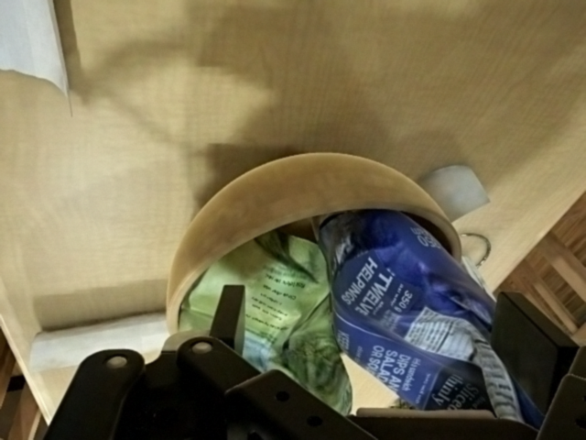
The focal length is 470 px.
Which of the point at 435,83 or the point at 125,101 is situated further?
the point at 435,83

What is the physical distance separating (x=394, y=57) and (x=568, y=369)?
13.24 inches

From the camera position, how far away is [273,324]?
43.6 cm

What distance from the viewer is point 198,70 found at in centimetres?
37.4

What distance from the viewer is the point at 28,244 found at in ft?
1.56

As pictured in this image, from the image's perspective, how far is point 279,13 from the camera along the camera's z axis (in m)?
0.35

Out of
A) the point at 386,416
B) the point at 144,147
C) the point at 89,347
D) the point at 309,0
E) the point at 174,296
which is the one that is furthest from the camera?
the point at 89,347

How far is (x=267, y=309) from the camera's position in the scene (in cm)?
42.6

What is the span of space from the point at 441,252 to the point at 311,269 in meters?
0.13

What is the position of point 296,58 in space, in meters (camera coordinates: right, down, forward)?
(0.003, -0.132, 0.386)

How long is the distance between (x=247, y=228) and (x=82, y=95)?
0.17m

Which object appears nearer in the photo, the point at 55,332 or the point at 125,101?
the point at 125,101

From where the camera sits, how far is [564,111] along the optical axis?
50.8 centimetres

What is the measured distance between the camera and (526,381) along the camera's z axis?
13.9 cm

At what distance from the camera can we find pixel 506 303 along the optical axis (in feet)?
0.50

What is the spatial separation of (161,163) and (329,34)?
0.19 meters

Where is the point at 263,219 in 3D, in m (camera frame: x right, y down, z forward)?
(-0.021, 0.000, 0.337)
